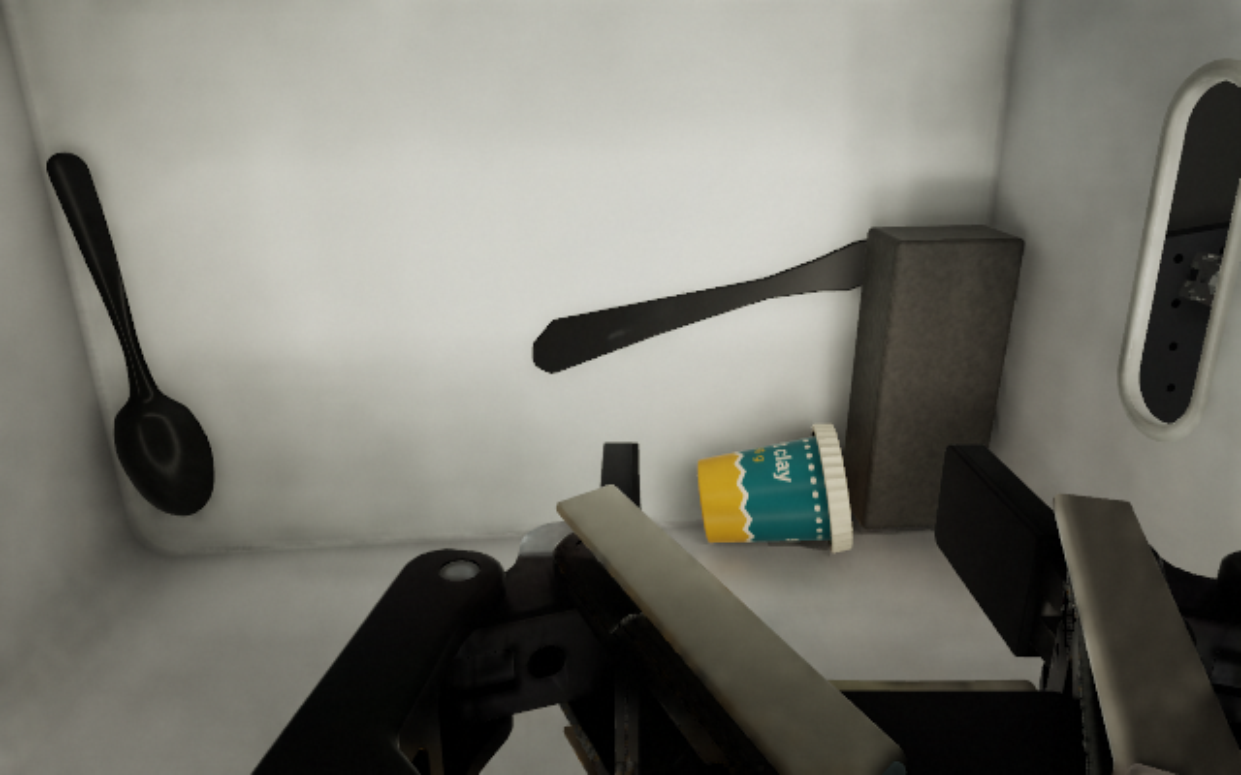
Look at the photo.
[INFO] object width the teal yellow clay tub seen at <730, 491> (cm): 4.9
